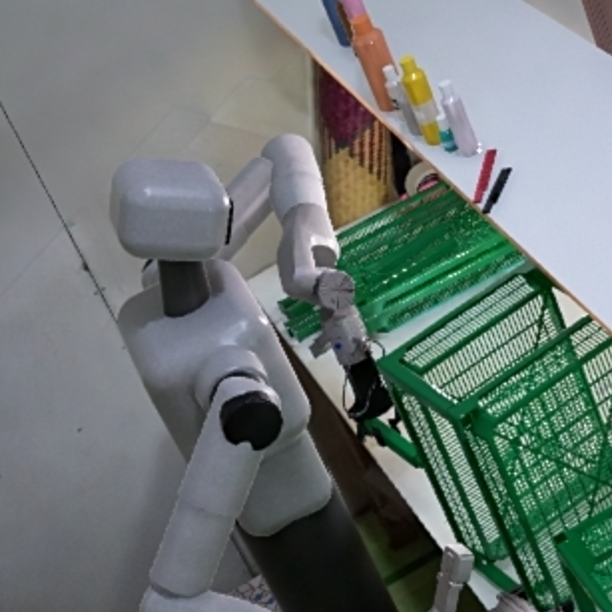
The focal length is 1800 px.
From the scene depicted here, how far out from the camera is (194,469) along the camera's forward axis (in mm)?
2424

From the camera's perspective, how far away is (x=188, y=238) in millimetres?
2502

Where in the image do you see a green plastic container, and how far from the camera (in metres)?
(457, 282), 3.264 metres

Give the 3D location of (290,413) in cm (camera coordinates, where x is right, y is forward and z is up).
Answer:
(-2.3, 259.3, -15.5)

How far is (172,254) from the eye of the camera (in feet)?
8.24

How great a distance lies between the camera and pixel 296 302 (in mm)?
3453

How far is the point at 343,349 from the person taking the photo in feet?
9.05

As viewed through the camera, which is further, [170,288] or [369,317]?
[369,317]

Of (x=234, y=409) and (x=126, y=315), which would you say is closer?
(x=234, y=409)

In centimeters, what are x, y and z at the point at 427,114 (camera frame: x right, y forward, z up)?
(17.4, 259.5, 27.4)

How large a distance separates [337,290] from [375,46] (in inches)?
14.42

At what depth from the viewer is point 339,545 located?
2787 mm

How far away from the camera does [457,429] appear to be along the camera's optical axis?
7.600 feet

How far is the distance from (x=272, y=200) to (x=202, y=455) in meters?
0.62

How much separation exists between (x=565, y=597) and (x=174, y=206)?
773mm

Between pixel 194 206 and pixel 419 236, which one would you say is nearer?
pixel 194 206

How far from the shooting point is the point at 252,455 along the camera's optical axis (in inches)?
95.12

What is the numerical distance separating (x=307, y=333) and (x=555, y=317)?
90.2 cm
